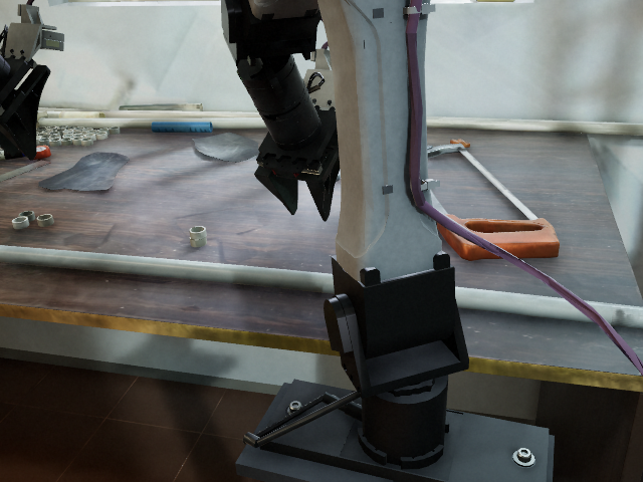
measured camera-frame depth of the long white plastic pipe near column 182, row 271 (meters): 0.751
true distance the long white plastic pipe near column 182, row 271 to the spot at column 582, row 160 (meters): 0.681
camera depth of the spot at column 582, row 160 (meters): 1.049
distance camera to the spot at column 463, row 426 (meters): 0.493
